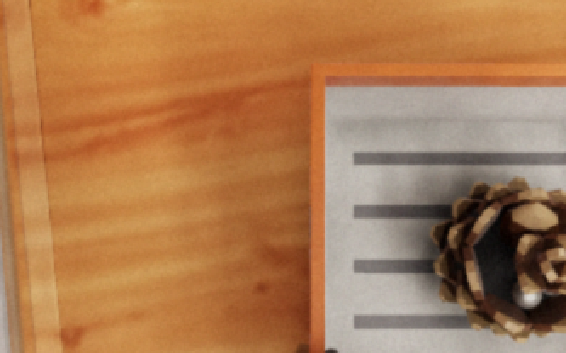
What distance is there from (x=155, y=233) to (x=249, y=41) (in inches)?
3.13

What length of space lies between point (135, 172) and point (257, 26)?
0.072 metres

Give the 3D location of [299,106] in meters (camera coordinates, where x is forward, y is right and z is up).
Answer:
(0.226, 0.006, 0.027)

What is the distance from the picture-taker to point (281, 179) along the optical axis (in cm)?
22.5

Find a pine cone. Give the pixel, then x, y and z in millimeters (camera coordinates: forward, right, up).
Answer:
[471, 260], at (141, 44, -20)

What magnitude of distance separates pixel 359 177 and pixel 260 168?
2.15 inches

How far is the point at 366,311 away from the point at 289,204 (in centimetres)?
5.9

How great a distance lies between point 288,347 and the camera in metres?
0.220

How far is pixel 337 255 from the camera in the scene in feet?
0.590

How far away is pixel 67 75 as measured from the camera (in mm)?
234

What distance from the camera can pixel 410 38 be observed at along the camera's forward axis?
0.737 ft

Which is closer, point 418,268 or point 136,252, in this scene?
point 418,268

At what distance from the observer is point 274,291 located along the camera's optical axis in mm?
222

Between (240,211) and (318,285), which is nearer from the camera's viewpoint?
(318,285)

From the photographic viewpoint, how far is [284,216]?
224 mm

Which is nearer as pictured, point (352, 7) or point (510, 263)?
point (510, 263)

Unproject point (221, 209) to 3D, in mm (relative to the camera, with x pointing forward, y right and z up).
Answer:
(226, -22, -12)

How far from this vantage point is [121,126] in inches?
9.10
